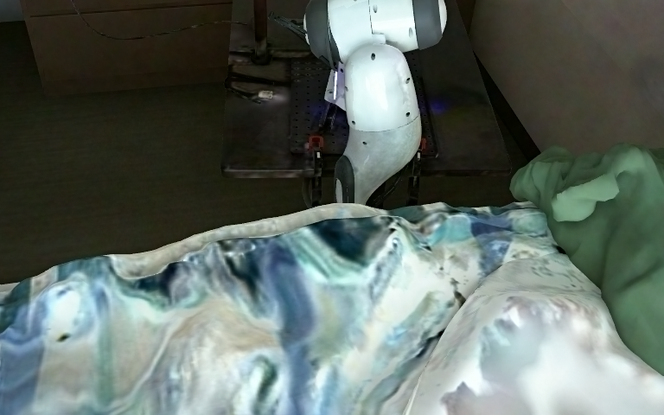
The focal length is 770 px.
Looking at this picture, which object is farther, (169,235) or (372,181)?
(169,235)

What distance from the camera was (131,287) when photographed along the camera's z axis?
833 millimetres

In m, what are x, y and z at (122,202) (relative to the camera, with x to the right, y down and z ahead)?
(-0.671, -0.015, 2.460)

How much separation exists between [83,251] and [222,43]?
37.32 inches

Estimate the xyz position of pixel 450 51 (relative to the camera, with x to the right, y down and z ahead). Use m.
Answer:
(0.295, -0.387, 1.908)

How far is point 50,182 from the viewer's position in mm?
2509

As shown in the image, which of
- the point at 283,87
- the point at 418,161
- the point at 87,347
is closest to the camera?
the point at 87,347

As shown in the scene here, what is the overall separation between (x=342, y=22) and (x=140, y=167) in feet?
5.207

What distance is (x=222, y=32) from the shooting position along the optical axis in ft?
9.095

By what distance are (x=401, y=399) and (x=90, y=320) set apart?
0.330 m

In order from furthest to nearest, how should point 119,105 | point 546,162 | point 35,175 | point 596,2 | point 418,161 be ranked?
point 119,105, point 35,175, point 596,2, point 418,161, point 546,162

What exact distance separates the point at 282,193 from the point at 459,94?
904 millimetres

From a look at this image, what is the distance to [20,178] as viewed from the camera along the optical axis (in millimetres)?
2517

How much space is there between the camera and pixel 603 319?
0.776 metres

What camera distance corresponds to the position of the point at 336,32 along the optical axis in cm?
114.8

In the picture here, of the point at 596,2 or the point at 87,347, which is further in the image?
the point at 596,2

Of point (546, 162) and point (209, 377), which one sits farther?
point (546, 162)

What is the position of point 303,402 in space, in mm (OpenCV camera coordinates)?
(-28, 185, 731)

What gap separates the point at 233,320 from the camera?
0.798 meters

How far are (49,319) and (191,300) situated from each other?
5.71 inches

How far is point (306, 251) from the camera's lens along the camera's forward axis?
2.862 feet

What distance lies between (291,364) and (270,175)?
83.3 centimetres

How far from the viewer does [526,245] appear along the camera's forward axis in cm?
89.4
